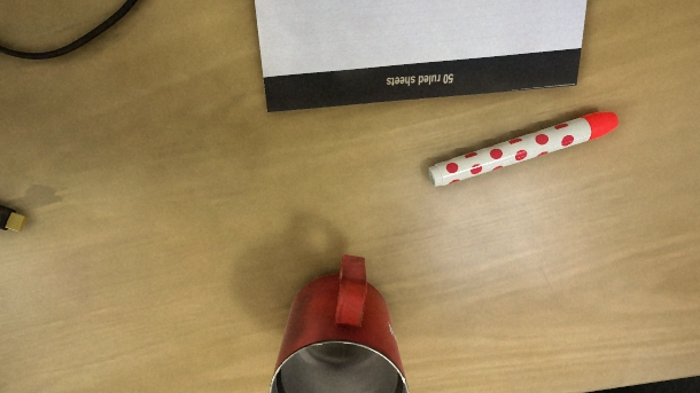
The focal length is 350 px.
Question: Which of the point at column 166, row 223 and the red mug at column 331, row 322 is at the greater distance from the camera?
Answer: point at column 166, row 223

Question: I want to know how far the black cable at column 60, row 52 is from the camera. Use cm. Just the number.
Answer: 23.8

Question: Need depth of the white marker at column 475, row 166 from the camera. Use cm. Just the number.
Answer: 25.4

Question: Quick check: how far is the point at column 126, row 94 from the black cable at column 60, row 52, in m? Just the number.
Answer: 0.052

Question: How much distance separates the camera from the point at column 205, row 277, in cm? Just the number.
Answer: 28.4

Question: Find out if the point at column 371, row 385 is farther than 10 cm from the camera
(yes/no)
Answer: yes

